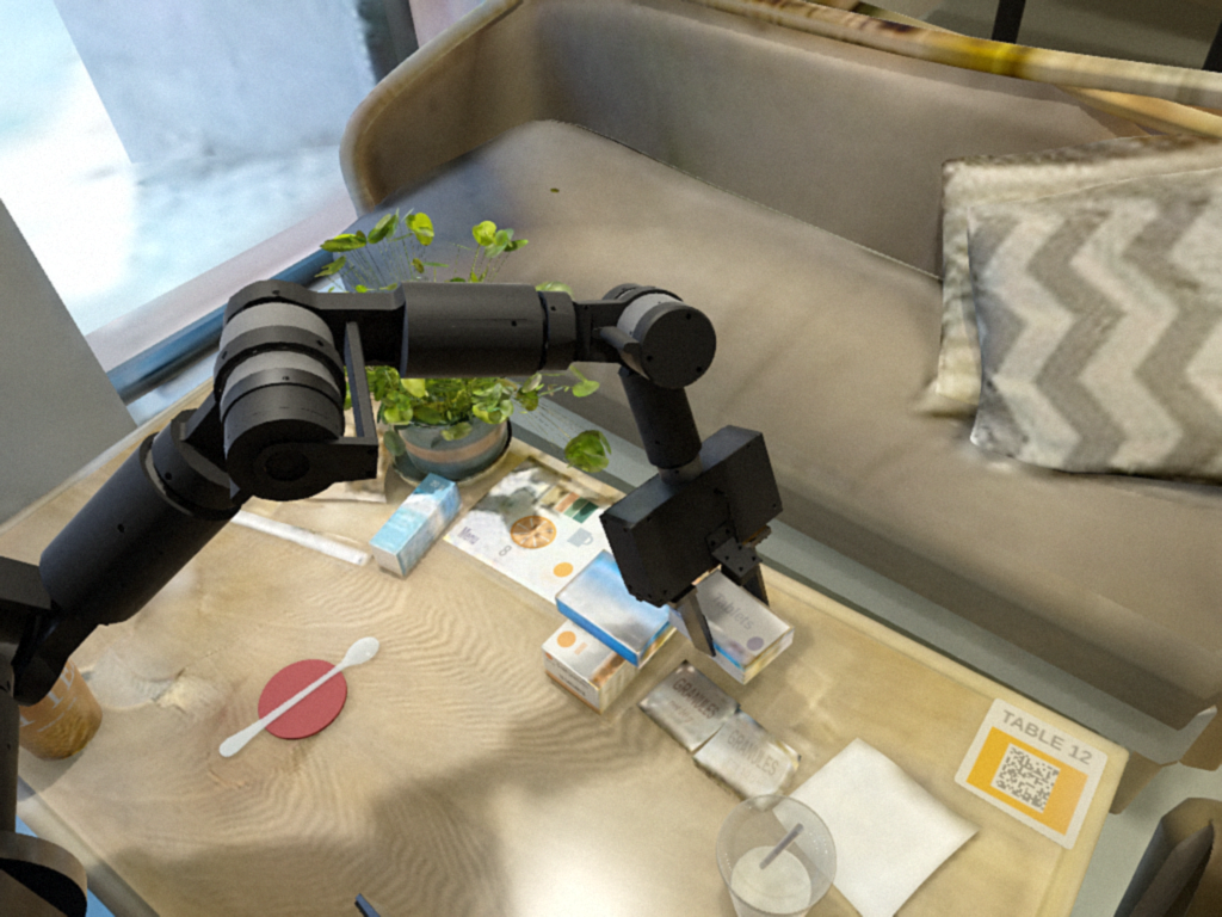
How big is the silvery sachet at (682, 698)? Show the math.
Real size ~ 7.3 cm
Opposite edges: (663, 679), (715, 731)
Apparent size = sqrt((715 - 663)**2 + (731 - 679)**2) = 74 px
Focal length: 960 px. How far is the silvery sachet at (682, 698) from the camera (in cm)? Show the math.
Depth = focal length * real size / apparent size = 960 * 7.3 / 74 = 94.7 cm
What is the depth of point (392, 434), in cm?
105.7
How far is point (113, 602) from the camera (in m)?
0.633
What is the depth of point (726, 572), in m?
0.824
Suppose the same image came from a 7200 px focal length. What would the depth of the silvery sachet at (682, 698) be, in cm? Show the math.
Depth = focal length * real size / apparent size = 7200 * 7.3 / 74 = 710.3 cm
